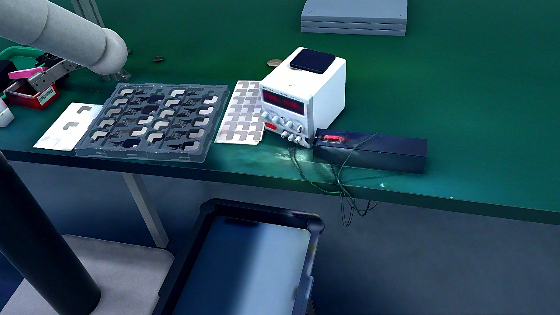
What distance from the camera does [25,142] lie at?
1145 millimetres

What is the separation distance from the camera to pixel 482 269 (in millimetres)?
1604

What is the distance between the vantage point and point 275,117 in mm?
1026

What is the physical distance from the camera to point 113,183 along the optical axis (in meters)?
2.066

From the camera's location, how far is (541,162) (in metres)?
0.962

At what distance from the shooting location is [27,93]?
1.307m

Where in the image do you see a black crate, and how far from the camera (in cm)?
(186,264), 97.8 cm

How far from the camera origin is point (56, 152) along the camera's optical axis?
1106 mm

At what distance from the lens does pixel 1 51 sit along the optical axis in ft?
4.963

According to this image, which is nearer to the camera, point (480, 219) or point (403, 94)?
point (403, 94)

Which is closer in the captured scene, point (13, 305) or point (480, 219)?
point (13, 305)

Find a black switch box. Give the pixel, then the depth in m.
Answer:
(392,155), 0.942 m

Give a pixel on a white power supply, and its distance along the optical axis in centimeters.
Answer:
[284, 106], 99.5 centimeters

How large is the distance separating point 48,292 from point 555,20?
1.724 metres

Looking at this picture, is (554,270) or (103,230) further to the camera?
(103,230)

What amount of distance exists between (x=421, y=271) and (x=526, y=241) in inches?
17.47

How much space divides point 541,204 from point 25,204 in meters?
1.130

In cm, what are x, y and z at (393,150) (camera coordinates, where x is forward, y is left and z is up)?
(94.1, -24.7, 1.5)

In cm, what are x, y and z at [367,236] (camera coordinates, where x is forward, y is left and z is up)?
(174.5, -35.3, -31.8)

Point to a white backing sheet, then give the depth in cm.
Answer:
(51,139), 114.0 cm

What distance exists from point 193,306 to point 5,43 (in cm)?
125.0
